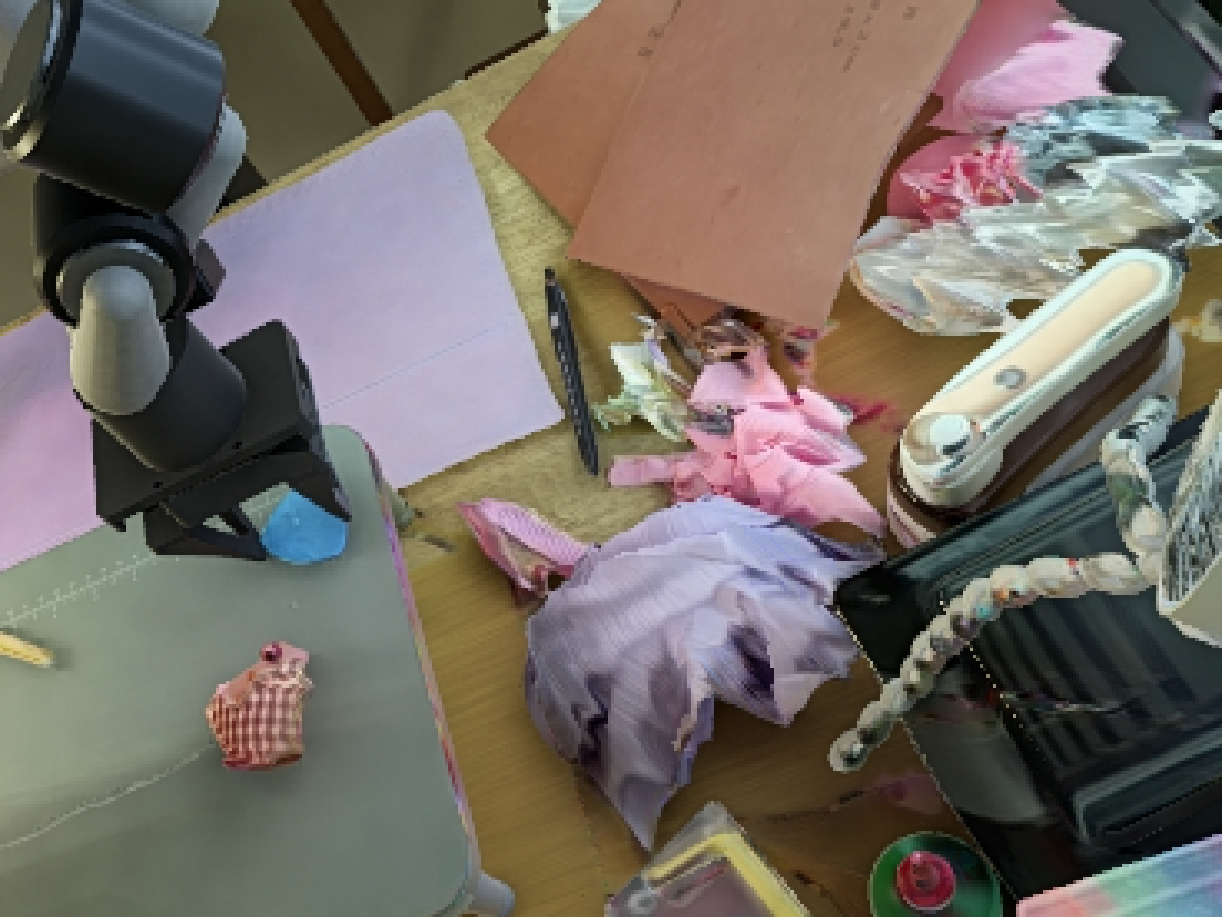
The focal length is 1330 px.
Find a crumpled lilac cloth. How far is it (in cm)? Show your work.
Position in the image: (662, 666)
Edge pixels: (555, 751), (816, 532)
Size in pixels = √((816 - 555)² + (751 - 532)²) = 341 px
Physical size ≈ 16.5 cm
Distance = focal length · physical size / size in pixels = 1330 · 16.5 / 341 = 64.4 cm
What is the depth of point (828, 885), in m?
0.58
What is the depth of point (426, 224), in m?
0.83
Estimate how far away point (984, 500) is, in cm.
56.1
